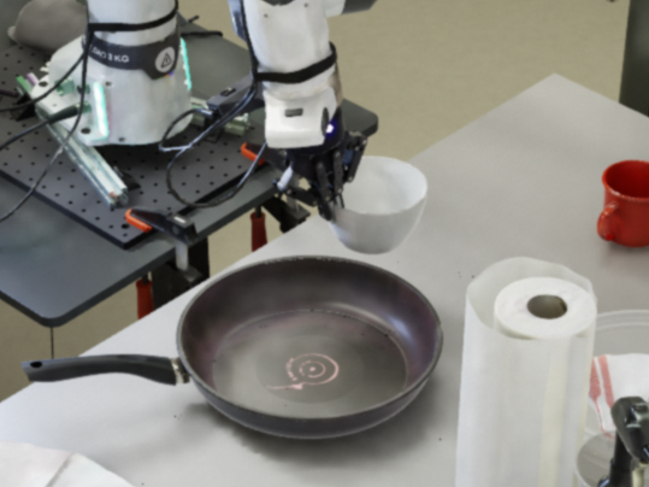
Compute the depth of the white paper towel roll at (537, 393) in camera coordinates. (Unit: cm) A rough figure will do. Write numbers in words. two hundred thirty-seven centimetres
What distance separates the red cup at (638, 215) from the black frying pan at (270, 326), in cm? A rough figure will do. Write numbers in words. forty-nine centimetres
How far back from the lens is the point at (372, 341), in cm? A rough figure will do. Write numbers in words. two hundred seventy-seven centimetres
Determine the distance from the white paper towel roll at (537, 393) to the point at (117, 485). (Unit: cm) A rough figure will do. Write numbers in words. forty-nine centimetres
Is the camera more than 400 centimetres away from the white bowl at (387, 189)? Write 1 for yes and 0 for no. 0
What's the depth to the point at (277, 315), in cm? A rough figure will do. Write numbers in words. two hundred eighty-one centimetres
